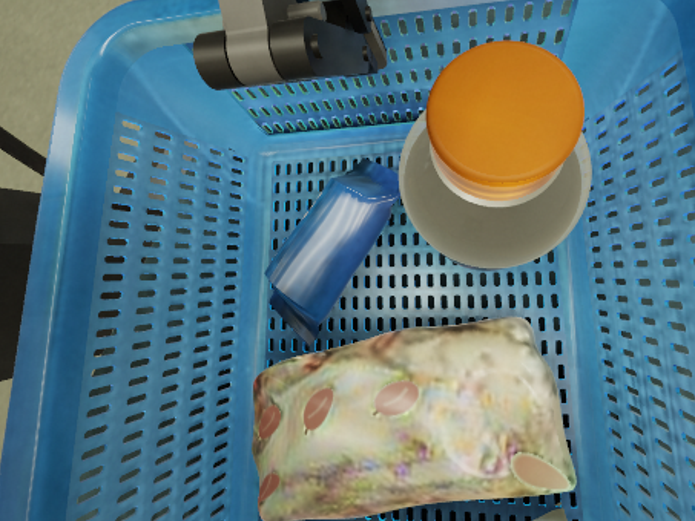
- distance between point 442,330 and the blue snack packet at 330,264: 6.6 cm
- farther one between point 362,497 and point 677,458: point 362,497
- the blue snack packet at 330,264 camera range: 20.8 cm
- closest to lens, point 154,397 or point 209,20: point 209,20
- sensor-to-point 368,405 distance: 19.7 cm
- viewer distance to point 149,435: 20.9 cm
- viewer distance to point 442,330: 20.0 cm
